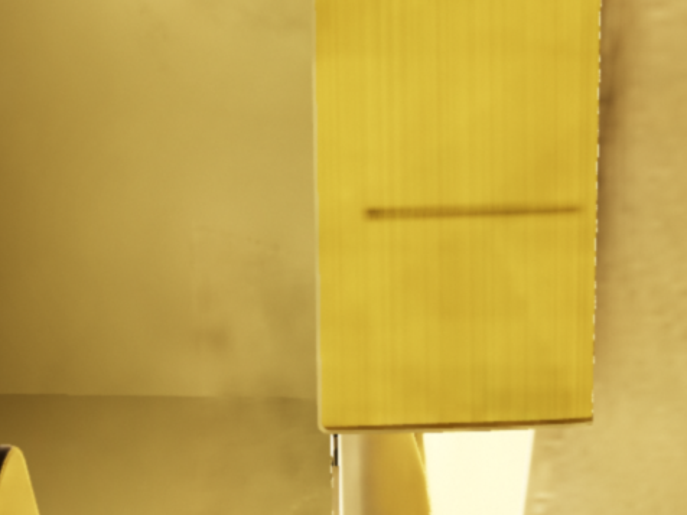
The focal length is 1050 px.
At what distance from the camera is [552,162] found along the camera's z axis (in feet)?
0.338

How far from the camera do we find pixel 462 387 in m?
0.104

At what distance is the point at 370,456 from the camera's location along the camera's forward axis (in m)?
0.311

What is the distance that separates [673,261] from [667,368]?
0.016m

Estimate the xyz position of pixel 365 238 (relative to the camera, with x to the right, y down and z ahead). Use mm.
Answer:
(2, -2, 103)

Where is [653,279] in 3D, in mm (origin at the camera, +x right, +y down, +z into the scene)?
(37, 3, 126)

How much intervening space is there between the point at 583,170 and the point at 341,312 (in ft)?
0.090

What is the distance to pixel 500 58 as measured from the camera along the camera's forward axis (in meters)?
0.102

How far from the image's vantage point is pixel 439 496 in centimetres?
26.6

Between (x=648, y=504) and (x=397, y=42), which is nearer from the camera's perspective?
(x=397, y=42)

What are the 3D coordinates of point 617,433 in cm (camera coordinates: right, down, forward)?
(3.6, 2.3, 13.8)

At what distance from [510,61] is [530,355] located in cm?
2.9

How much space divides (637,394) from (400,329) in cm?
4.6

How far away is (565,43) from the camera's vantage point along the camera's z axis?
0.102 metres

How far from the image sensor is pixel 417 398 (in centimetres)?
10.4

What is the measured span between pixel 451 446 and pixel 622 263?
12.2cm

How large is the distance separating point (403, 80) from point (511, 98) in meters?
0.011

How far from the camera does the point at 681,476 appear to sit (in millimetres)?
142

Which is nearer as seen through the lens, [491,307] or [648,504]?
[491,307]

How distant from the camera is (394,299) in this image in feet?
0.340

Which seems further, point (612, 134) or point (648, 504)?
point (648, 504)
